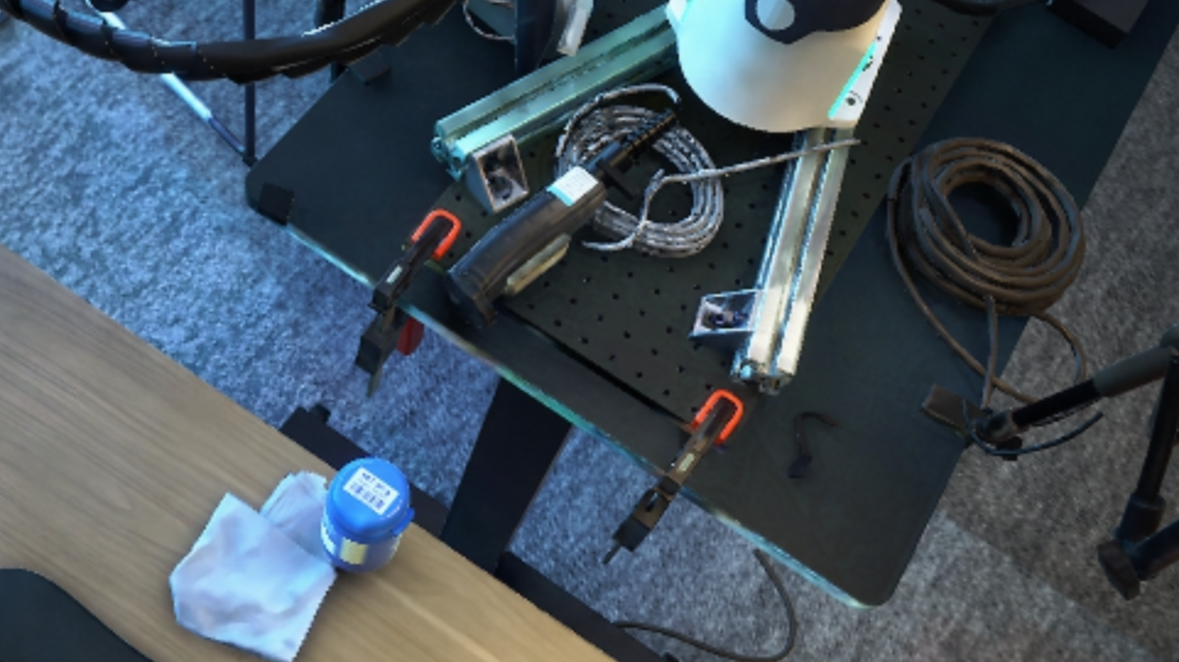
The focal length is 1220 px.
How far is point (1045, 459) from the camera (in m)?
1.872
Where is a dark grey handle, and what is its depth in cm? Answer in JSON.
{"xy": [466, 285], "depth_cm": 92.5}
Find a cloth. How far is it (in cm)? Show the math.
Location: (256, 562)
Edge pixels: (219, 641), (308, 470)
Apparent span = √((308 - 219)² + (641 - 470)²) = 193 px
Real span ≈ 14.1 cm
Distance = focal length × real span / apparent span = 1220 × 14.1 / 193 = 89.1 cm
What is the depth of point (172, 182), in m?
1.861
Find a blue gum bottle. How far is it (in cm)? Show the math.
Location: (366, 530)
Edge pixels: (326, 495), (401, 533)
Apparent span = √((401 - 326)² + (533 - 495)²) = 84 px
Real span ≈ 5.6 cm
Distance = focal length × real span / apparent span = 1220 × 5.6 / 84 = 81.3 cm
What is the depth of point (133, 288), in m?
1.780
